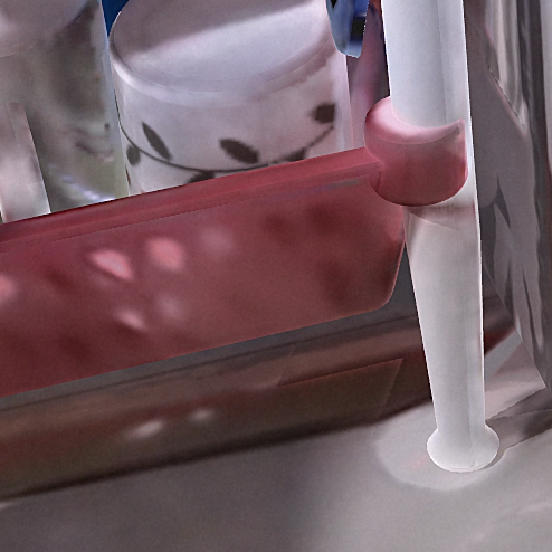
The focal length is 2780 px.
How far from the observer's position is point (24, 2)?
889 mm

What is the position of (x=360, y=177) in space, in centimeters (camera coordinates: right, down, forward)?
(2.5, -3.0, 84.0)

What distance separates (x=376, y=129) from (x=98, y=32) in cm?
10.8

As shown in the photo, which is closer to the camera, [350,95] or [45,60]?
[45,60]

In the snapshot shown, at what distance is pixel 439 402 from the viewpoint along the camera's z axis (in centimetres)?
89.0

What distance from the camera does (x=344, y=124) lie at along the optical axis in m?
0.874

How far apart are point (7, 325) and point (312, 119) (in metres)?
0.113

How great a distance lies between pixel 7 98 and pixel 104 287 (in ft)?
0.225

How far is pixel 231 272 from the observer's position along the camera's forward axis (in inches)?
33.77

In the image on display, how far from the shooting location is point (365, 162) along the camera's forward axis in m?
0.828

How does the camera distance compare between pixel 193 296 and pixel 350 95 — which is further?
pixel 350 95

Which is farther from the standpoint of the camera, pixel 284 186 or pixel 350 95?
pixel 350 95

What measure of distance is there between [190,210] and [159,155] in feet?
0.132

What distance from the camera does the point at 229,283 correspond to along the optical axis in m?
0.861

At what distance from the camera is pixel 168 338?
0.874 m

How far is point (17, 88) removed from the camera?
865 millimetres

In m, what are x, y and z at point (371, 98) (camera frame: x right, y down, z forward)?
(0.031, -0.057, 0.902)

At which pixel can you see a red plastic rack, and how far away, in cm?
(133, 288), 85.4 cm
